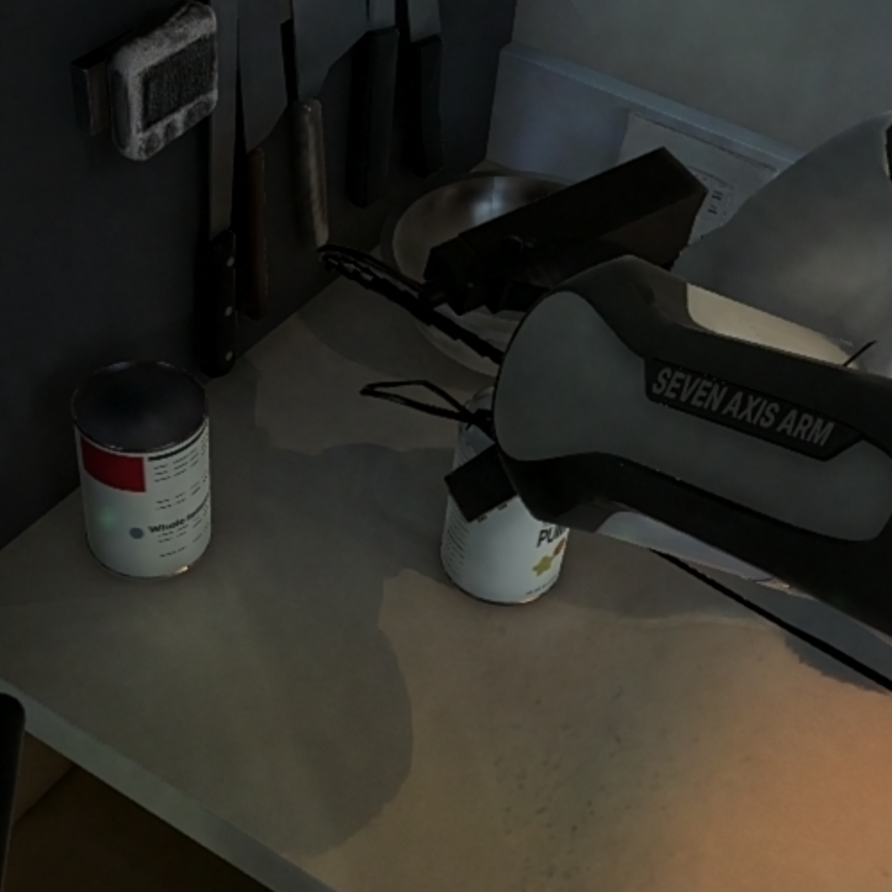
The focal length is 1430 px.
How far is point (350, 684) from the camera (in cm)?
81.3
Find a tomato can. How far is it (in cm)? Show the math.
Pixel: (125, 430)
Edge pixels: (138, 360), (144, 581)
Apparent size = sqrt((144 - 138)^2 + (581 - 360)^2) = 221 px
True size ≈ 13.0 cm
Depth = focal length * true size / apparent size = 1430 * 13.0 / 221 = 84.1 cm
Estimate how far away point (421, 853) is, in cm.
74.2
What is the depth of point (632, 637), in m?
0.853
